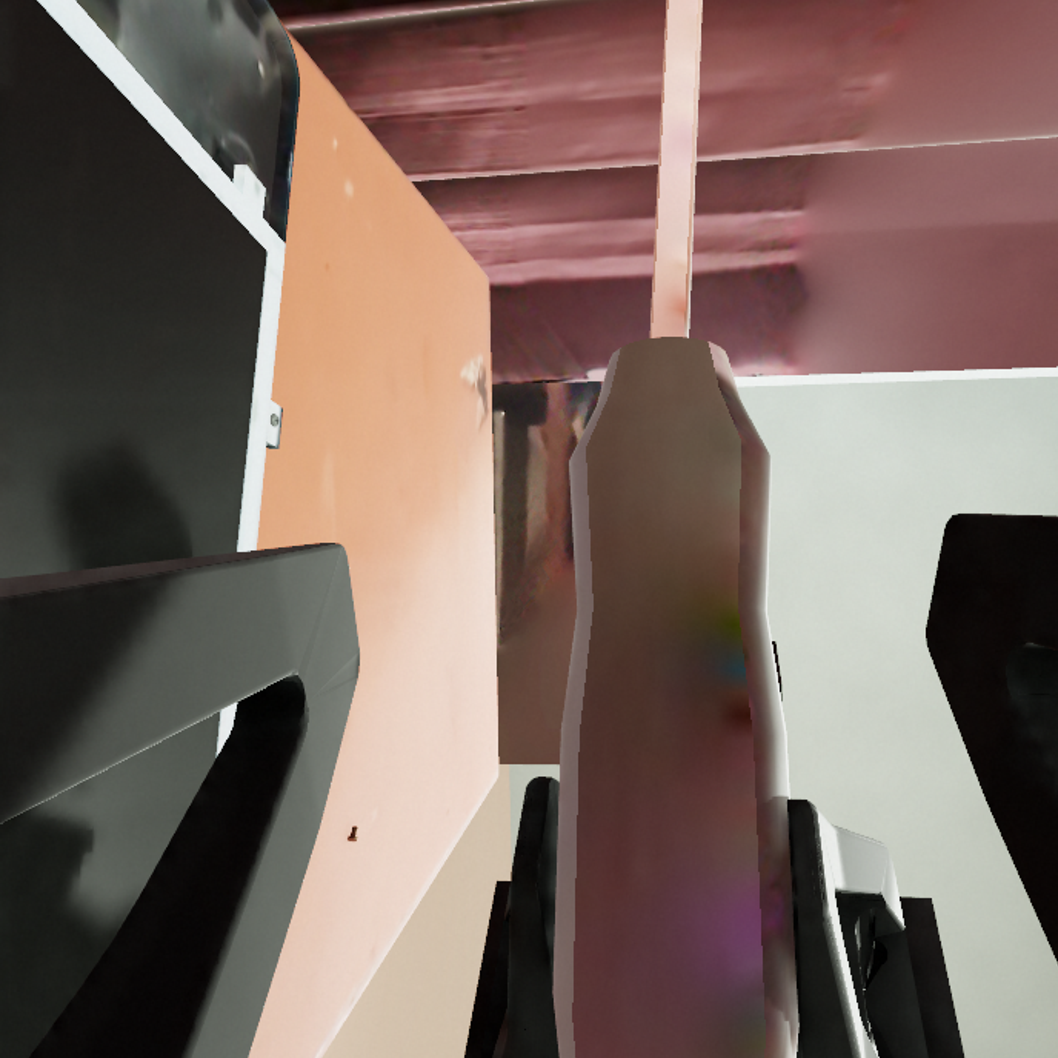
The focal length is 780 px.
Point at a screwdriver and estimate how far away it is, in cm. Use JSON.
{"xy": [640, 749], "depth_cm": 9.5}
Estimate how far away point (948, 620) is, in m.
0.075
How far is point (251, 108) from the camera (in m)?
0.261
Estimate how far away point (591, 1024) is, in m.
0.091
